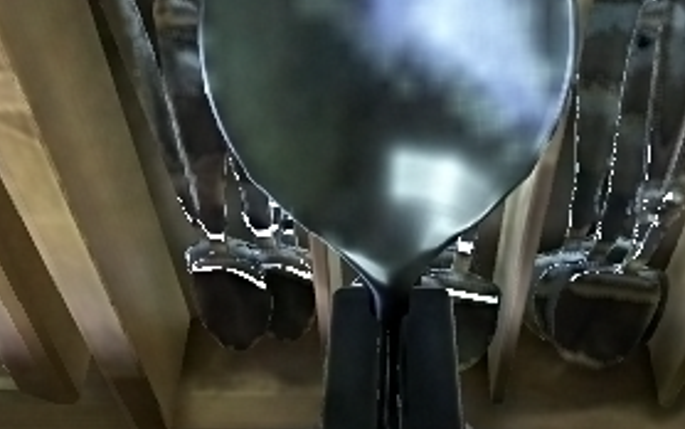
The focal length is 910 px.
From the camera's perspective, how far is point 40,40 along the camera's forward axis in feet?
0.774

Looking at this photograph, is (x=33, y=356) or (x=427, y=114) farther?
(x=33, y=356)

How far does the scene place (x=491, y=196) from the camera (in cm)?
10.7

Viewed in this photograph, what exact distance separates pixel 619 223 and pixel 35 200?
0.183 meters

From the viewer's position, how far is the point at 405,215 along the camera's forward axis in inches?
4.42

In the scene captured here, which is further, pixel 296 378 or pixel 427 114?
pixel 296 378

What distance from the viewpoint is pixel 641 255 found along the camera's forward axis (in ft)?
1.007

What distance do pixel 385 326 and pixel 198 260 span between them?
0.221 m

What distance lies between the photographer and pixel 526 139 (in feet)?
0.331

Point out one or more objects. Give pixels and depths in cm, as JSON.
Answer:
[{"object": "spoon", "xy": [599, 324], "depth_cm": 35.4}]

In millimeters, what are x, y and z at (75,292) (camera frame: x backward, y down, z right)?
(-288, 25, -84)

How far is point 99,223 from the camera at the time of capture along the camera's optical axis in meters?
0.280

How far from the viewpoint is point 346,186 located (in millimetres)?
111

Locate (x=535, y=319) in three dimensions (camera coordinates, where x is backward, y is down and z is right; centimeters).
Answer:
(-36.0, 4.2, 7.8)

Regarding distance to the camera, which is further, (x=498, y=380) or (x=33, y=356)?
(x=498, y=380)

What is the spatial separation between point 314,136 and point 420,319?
2.9 cm

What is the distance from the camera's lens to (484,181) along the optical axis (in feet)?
0.352

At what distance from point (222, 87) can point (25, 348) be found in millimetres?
253
